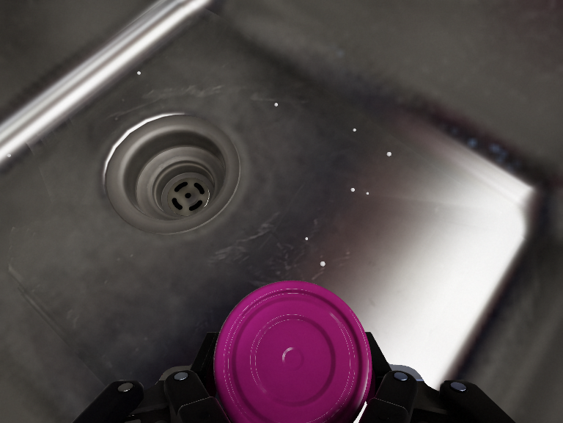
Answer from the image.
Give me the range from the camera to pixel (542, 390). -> Roughly 19.3 cm.
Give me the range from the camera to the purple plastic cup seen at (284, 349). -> Roughly 12.9 cm.
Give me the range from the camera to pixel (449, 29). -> Roughly 24.2 cm.
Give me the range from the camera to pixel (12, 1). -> Roughly 24.6 cm.
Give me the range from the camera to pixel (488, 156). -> Roughly 28.3 cm.
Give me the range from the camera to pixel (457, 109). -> Roughly 28.1 cm.
